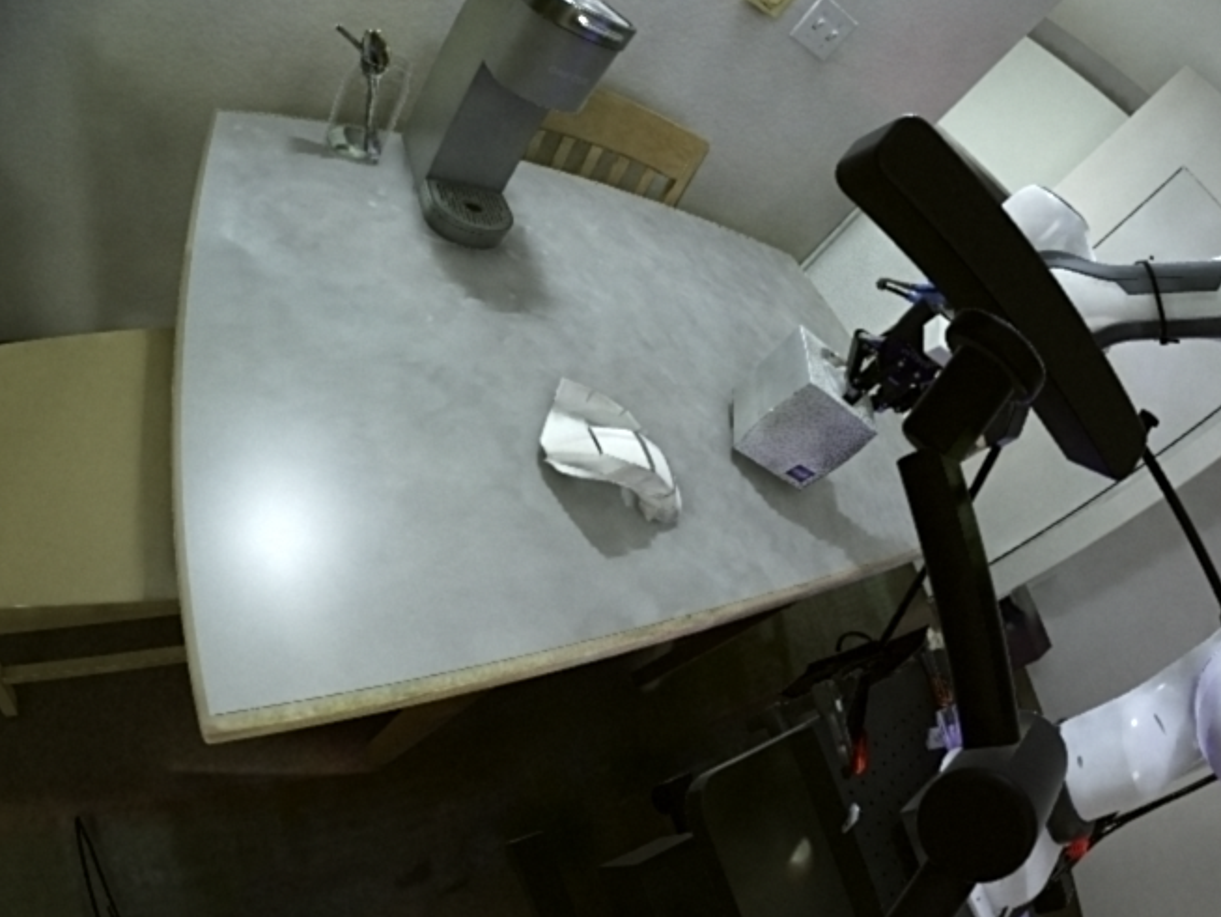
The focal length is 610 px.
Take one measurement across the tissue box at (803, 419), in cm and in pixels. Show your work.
Physical span ≈ 15.6 cm
Opposite edges: (755, 368), (844, 463)
Span in the image = √((844 − 755)² + (463 − 368)²) = 130 px
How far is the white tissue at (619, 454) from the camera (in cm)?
59.3
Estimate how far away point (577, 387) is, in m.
0.56
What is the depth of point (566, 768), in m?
1.19
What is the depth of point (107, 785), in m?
0.70
